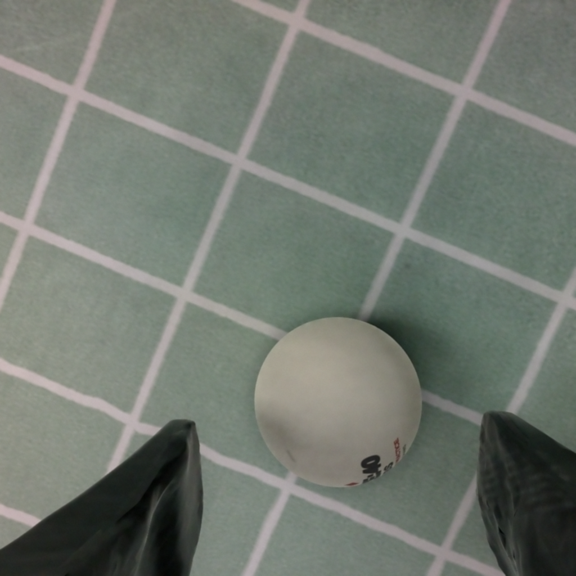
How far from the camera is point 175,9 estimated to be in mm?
154

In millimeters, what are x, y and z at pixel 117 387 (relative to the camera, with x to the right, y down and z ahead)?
(-48, 28, 165)

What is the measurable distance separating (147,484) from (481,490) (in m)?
0.063

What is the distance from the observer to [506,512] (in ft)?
0.327

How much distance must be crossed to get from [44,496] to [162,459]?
0.303 feet

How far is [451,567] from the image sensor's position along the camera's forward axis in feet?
0.543

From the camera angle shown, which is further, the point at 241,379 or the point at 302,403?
the point at 241,379

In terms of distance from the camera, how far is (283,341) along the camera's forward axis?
5.41 inches

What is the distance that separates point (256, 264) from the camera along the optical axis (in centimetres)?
16.0

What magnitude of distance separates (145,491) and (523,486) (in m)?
0.060

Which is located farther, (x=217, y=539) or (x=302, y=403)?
(x=217, y=539)

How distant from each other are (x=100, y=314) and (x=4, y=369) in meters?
0.032

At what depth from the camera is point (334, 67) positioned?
0.154m

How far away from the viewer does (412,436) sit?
131 millimetres

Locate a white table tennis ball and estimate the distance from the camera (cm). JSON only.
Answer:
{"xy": [331, 420], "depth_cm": 12.2}

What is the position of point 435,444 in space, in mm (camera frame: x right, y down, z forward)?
(41, 44, 162)

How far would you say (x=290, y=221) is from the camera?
0.158 meters
